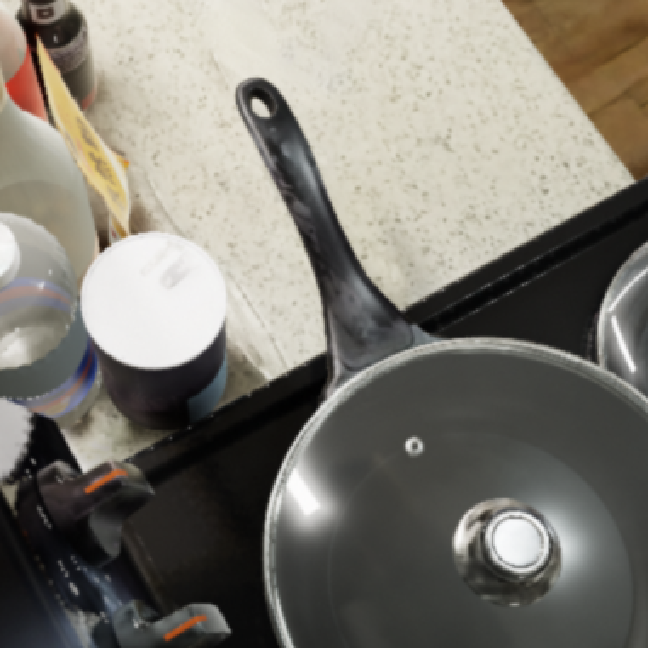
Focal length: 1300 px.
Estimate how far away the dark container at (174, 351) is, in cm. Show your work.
Actual size: about 8.2 cm
Edges: (88, 331), (225, 331)
Size in the image = 225 - 88 = 137 px
Distance = focal length * actual size / size in the image = 1300 * 8.2 / 137 = 77.8 cm
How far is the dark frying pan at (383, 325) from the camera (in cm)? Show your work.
Actual size: about 19.1 cm
Edges: (238, 86), (379, 361)
Size in the image = sqrt((379 - 238)^2 + (361 - 86)^2) = 309 px
Distance = focal length * actual size / size in the image = 1300 * 19.1 / 309 = 80.4 cm
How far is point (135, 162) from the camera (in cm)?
95.3
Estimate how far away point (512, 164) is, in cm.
95.8
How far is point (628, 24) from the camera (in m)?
2.02
